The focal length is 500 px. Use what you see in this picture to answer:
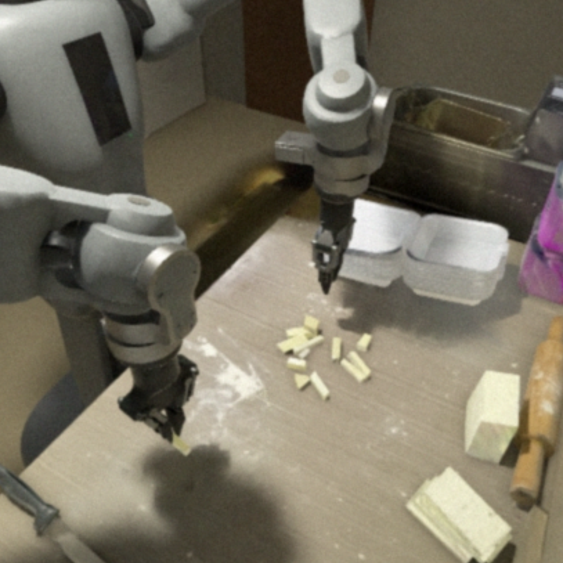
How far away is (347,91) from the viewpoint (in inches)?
21.87

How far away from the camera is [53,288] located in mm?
418

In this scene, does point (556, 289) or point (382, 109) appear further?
point (556, 289)

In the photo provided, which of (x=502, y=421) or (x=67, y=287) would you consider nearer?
(x=67, y=287)

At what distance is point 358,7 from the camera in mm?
597

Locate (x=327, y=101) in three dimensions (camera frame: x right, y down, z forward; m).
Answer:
(0.052, -0.202, 0.565)

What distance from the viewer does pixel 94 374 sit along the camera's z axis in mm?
1171

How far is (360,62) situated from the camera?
0.610 m

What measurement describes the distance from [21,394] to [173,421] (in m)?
1.477

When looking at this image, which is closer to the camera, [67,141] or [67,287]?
[67,287]

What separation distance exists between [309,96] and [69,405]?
1.250 meters

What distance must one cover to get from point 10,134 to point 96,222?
42.0cm

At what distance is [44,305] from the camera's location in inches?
85.73

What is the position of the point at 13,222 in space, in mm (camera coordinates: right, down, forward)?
(-193, -43, 373)

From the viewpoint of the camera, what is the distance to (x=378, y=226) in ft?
3.183

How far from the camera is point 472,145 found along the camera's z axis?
1018 mm

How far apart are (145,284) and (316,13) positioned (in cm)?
41.2
